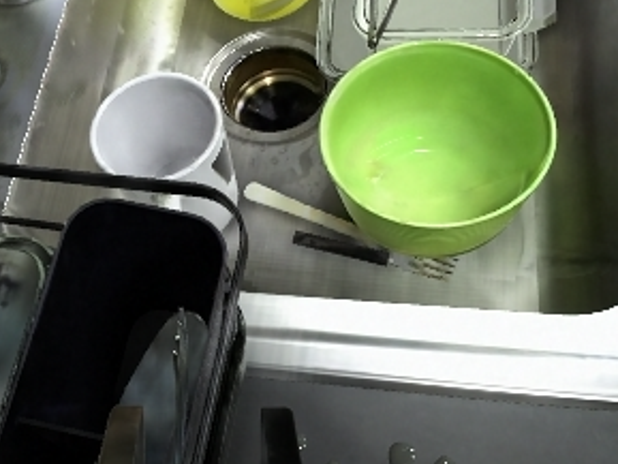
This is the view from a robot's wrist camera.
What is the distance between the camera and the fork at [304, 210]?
57 centimetres
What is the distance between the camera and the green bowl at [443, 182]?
58 centimetres
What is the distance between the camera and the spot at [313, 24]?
67 centimetres
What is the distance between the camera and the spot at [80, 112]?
56 centimetres
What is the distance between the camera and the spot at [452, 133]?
59 centimetres
